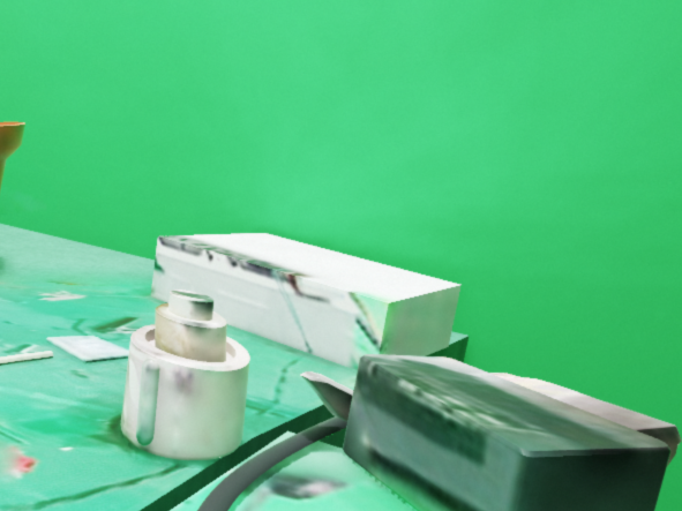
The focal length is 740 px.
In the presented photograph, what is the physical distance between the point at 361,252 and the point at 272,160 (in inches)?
5.48

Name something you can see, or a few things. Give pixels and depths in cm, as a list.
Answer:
- white box [278,280]: 61.5 cm
- white stepped cylinder [180,407]: 37.7 cm
- white flat rectangle [96,346]: 52.0 cm

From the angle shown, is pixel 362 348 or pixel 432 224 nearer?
pixel 362 348

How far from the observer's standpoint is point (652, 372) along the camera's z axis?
0.71 metres

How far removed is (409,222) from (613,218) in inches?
7.46

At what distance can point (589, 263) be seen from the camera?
2.362ft

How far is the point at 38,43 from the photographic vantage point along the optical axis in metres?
0.87

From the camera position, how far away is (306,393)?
20.23 inches

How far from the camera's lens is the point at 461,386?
0.40m

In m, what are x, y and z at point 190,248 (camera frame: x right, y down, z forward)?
(-0.137, -0.006, 0.660)

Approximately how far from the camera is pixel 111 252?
0.86m

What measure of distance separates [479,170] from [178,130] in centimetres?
33.8

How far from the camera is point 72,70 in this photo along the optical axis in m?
0.86

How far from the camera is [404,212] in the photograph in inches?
30.11

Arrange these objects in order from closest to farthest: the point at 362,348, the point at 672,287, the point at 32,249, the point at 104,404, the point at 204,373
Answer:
the point at 204,373 < the point at 104,404 < the point at 362,348 < the point at 672,287 < the point at 32,249

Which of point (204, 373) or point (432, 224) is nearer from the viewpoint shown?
point (204, 373)

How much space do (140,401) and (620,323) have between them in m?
0.50

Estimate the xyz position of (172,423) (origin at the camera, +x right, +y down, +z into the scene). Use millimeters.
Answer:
(-89, 88, 378)
